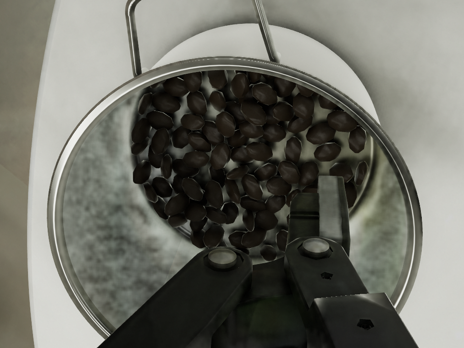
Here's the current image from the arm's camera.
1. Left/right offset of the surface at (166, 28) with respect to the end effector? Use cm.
left by 7.5
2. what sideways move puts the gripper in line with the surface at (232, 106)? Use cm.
left by 5.3
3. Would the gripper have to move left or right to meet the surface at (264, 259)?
left
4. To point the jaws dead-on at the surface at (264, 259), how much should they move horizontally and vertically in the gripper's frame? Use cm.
left by 4.1, down by 4.3
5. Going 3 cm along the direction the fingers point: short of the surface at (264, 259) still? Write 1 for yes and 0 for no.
1
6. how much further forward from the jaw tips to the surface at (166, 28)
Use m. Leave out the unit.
0.051
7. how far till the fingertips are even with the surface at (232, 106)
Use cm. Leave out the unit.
4.6
